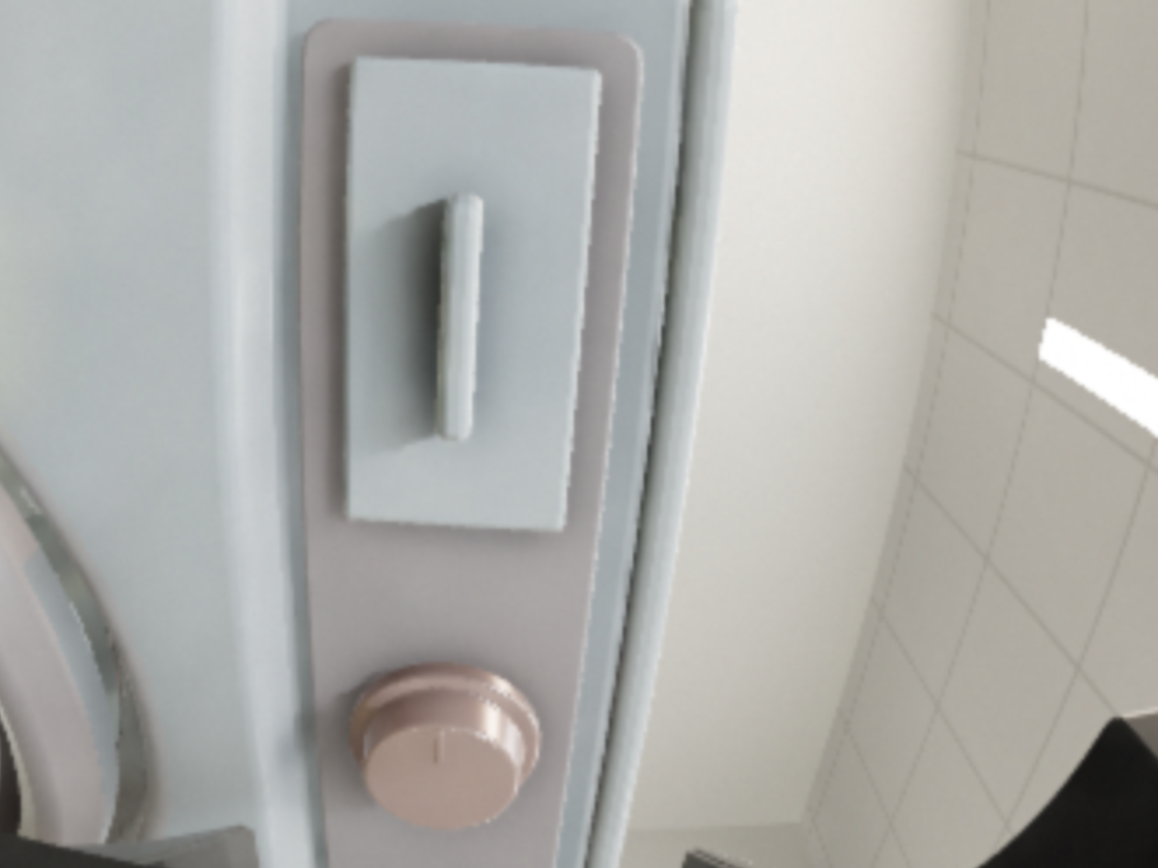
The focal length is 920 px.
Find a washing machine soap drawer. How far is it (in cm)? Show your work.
Position in the image: (502, 369)
Endpoints: (450, 524), (476, 63)
Apparent size = √((476 − 450)² + (524 − 63)²) = 462 px
True size ≈ 9.9 cm
Distance from the camera = focal length × true size ÷ apparent size = 920 × 9.9 ÷ 462 = 19.7 cm
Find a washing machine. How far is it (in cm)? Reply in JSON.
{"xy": [71, 267], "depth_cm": 17.3}
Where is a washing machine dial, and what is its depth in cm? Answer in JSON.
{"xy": [411, 750], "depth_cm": 20.0}
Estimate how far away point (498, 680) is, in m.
0.213
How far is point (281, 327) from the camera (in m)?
0.195
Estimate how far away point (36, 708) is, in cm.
18.0
